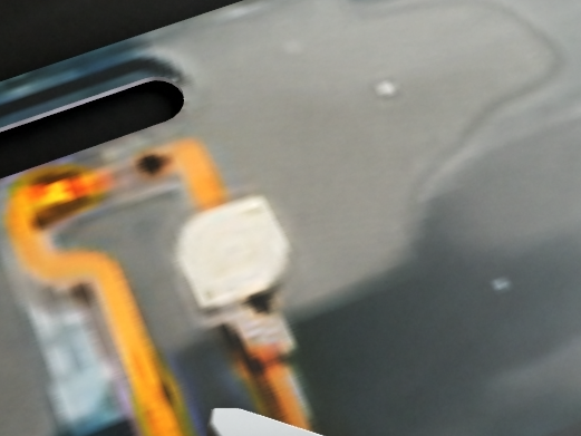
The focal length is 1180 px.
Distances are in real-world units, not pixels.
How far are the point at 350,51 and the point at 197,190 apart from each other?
0.03m

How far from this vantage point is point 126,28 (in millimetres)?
155

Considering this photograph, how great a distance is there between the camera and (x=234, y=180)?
0.14m

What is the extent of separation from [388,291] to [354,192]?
14mm

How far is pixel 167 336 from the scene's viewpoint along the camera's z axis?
0.13m

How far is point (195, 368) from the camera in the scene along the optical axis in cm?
12.9

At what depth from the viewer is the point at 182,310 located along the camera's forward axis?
0.13 metres

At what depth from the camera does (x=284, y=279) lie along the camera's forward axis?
0.14m

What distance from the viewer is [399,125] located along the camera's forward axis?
0.15 m

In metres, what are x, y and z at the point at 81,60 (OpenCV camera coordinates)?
(-0.027, -0.020, 0.149)

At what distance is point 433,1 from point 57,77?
0.05 metres

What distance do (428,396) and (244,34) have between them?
54 millimetres

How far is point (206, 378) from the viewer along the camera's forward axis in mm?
129

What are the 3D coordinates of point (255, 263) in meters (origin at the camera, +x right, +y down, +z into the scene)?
(-0.004, 0.005, 0.136)

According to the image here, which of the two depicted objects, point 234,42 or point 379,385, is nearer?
point 379,385

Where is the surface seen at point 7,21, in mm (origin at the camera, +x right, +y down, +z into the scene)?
(-37, -26, 155)

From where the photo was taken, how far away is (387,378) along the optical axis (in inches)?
5.12

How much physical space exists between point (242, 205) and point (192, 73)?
0.02m

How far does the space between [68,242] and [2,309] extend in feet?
0.04
